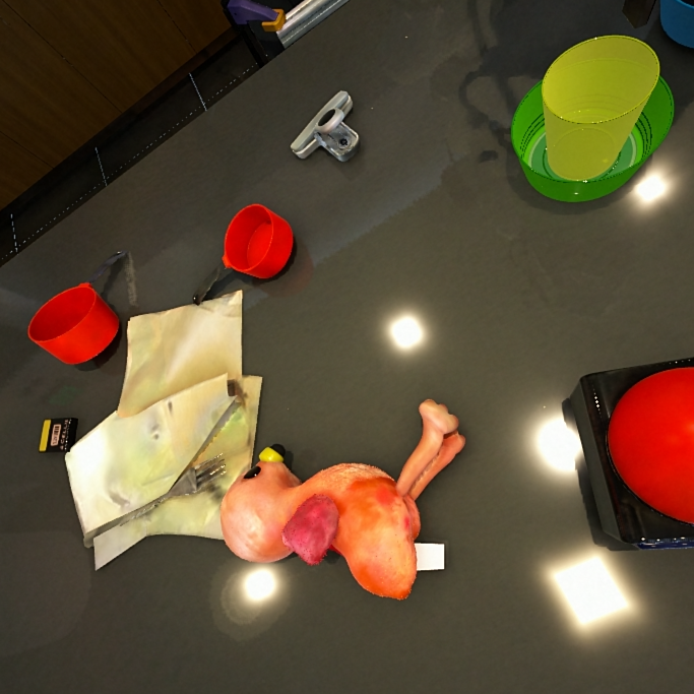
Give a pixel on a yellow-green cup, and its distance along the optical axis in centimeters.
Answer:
[580, 89], 38.9 centimeters

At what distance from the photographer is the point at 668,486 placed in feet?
0.787

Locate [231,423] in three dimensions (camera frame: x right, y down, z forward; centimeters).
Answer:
(-12.1, 7.9, 45.9)

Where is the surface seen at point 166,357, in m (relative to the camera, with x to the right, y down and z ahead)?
(-0.210, 0.012, 0.512)

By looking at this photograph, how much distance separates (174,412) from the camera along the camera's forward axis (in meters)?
0.469

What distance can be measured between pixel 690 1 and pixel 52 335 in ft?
2.443

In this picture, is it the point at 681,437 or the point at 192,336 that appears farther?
the point at 192,336

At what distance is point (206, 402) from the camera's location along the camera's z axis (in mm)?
451

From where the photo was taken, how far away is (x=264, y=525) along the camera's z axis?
1.154 ft

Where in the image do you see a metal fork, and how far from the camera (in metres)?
(191, 485), 0.445 metres

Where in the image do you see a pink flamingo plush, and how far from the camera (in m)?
(265, 494), 0.361 m

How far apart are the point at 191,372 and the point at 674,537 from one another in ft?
1.444

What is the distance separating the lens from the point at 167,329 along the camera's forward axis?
0.527 m

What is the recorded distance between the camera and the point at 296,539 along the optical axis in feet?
1.057

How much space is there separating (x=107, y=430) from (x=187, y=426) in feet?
0.400

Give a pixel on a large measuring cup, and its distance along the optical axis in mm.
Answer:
(71,317), 570 mm

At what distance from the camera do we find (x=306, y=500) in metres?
0.347

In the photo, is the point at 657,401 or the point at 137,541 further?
the point at 137,541

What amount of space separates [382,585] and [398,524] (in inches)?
1.71

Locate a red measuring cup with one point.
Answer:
[256, 236]

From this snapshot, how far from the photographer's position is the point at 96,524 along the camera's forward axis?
487 millimetres
